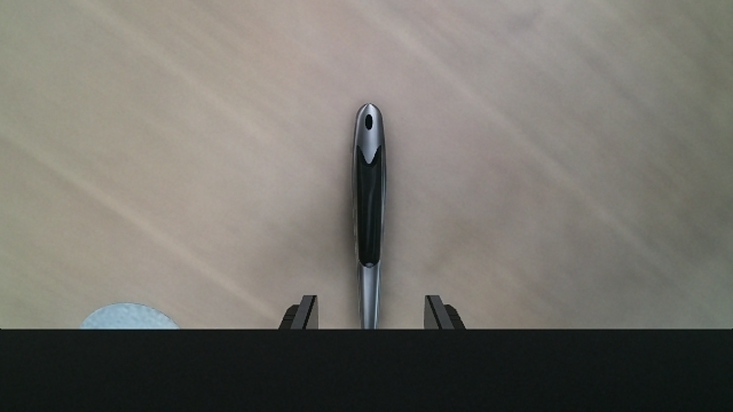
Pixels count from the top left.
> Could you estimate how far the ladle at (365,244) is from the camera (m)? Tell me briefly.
Close to 0.210 meters.
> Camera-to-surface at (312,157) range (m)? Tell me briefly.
Roughly 0.218 meters from the viewpoint.
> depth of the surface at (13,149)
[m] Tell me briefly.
0.216 meters.
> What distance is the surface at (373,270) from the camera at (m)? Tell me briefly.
About 0.222 meters from the camera.
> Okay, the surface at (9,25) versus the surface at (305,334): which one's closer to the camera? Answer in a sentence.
The surface at (305,334) is closest.
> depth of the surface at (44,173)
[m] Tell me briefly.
Roughly 0.219 meters from the viewpoint.
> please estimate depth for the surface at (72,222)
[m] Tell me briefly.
Somewhere near 0.225 meters.
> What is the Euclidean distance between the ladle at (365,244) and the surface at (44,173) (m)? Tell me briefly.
0.197 meters
